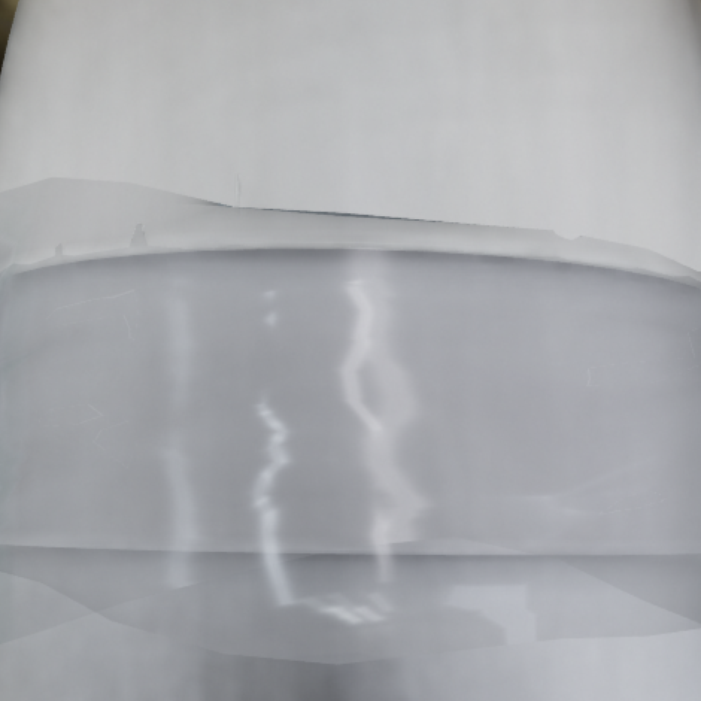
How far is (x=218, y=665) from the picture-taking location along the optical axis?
0.525 ft

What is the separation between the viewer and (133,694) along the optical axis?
16.3cm

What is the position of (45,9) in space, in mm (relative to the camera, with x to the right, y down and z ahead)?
(-41, -46, 187)

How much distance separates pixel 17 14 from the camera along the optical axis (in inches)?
7.92

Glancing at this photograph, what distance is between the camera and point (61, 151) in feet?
0.578

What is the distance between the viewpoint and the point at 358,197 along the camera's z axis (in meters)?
0.160

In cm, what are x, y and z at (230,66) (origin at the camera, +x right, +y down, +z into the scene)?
(-1.4, -3.4, 16.6)

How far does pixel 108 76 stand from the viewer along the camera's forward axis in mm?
173

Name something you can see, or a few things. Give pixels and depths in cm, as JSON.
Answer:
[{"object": "plastic-wrapped cylinder", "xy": [381, 452], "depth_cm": 14.6}]

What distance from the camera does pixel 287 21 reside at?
0.542 feet

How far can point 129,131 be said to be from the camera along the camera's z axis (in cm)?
16.9
